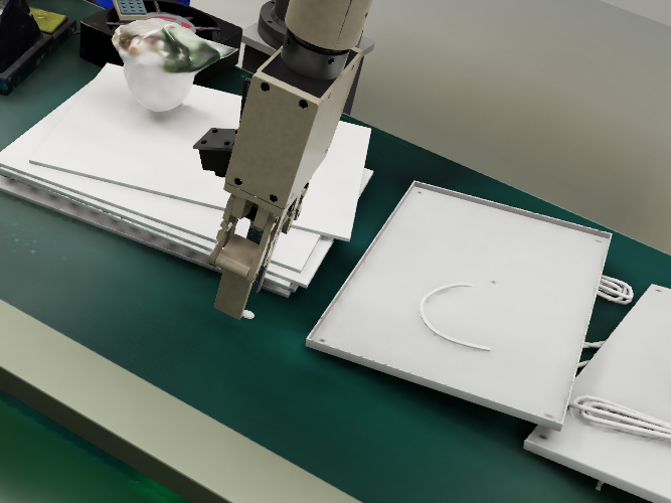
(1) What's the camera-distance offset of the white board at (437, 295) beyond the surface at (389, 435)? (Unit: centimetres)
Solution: 10.1
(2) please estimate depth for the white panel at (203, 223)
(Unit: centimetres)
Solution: 64.8
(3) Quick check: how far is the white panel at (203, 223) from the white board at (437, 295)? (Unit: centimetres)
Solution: 18.7
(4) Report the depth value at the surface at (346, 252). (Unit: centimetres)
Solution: 69.9
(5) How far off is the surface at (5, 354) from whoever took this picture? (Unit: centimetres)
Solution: 54.3
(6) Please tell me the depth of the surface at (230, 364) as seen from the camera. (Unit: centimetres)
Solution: 57.7
